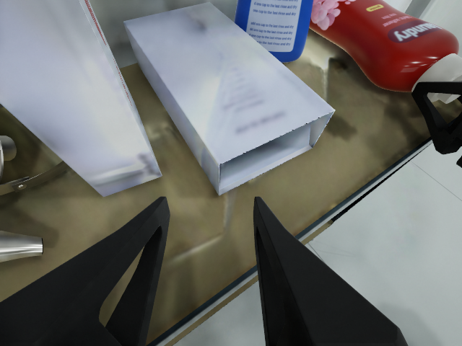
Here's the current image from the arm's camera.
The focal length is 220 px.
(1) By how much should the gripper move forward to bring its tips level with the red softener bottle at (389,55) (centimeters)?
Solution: Around 18.4 centimeters forward.
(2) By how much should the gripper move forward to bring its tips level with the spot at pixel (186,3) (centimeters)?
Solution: Around 32.6 centimeters forward.
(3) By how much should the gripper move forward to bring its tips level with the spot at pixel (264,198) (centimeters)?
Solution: Around 5.9 centimeters forward.
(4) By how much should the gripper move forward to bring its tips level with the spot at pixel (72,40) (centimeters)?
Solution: Around 2.9 centimeters forward.
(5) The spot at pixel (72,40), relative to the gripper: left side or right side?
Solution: Hmm, left.
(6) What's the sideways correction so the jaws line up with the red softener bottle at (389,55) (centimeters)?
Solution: 18.2 centimeters right, roughly.
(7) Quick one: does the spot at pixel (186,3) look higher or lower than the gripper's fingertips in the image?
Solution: In the image, the spot at pixel (186,3) appears higher than the gripper's fingertips.
